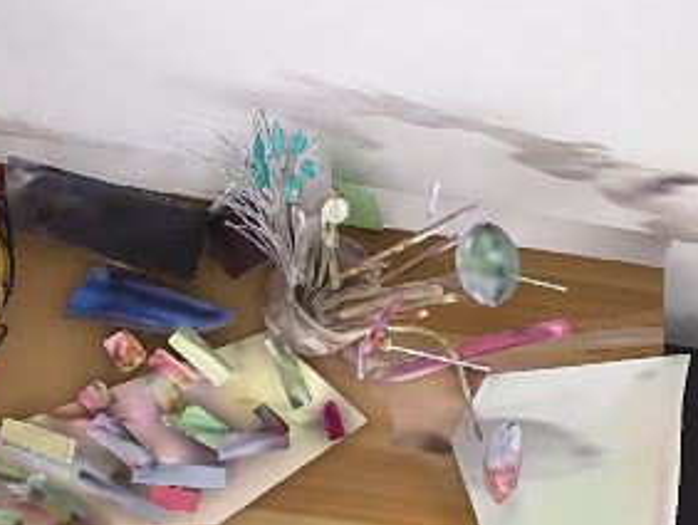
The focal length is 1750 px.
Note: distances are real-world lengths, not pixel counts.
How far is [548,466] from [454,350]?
0.487 ft

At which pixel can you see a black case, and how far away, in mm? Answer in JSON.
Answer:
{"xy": [97, 216], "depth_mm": 1253}

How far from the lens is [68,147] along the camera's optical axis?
130.0cm

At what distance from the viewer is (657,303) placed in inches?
55.15

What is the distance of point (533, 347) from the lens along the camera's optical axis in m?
1.363

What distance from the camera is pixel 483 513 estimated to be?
1.310 meters

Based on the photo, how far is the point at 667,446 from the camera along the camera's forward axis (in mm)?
1363

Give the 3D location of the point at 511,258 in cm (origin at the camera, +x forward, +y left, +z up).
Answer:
(110.5, -10.1, 0.2)

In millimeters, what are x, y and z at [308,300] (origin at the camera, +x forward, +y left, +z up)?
(1285, 30, -28)

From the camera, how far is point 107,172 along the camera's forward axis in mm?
1313

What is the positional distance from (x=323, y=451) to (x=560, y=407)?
0.628ft

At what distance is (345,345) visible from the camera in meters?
1.301

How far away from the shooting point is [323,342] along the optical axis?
4.023 feet

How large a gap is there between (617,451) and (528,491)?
0.080m

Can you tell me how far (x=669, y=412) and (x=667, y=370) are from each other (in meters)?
0.033
